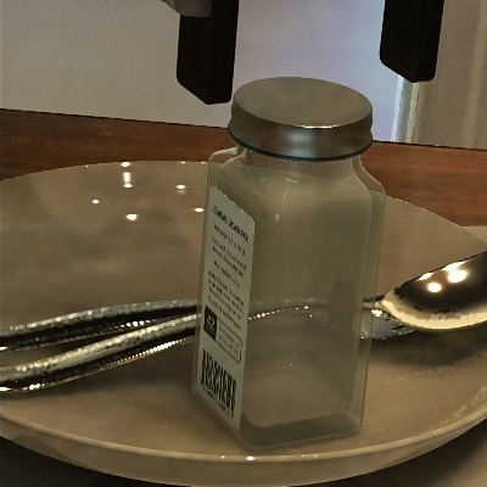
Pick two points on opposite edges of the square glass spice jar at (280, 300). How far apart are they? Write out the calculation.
True size: about 5.6 cm
Endpoints: (198, 293), (374, 309)
Size in the image = sqrt((374 - 198)^2 + (309 - 293)^2) = 177 px
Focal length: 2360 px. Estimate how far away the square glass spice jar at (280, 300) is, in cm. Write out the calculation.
Depth = focal length * true size / size in the image = 2360 * 5.6 / 177 = 74.7 cm
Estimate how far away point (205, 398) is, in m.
0.740
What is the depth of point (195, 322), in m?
0.756
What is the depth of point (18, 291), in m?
0.806
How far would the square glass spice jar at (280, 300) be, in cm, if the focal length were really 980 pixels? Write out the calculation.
Depth = focal length * true size / size in the image = 980 * 5.6 / 177 = 31.0 cm
